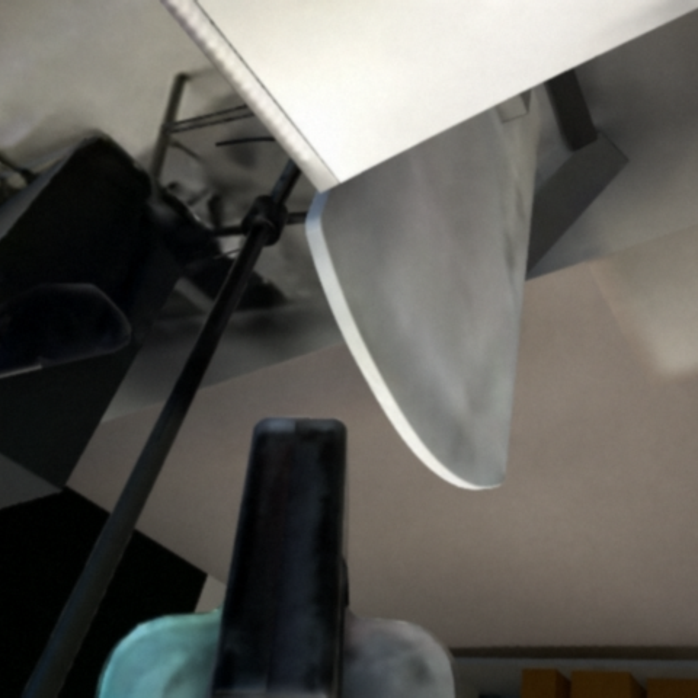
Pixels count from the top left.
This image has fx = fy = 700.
How far is the spot at pixel (220, 5) laterally from where the fingertips are, in centimetres?
Left: 5.0 cm
Tell me the sideways distance I'd have to cover to line up with the spot at pixel (445, 64). (in centimetres)
Right: 3.7 cm
In this image, is the spot at pixel (323, 269) less than 10 cm from the tips of the fingers? Yes or no?
No
How far should the end effector advance along its axis to be level with the spot at pixel (220, 5), in centimetres?
22.4 cm
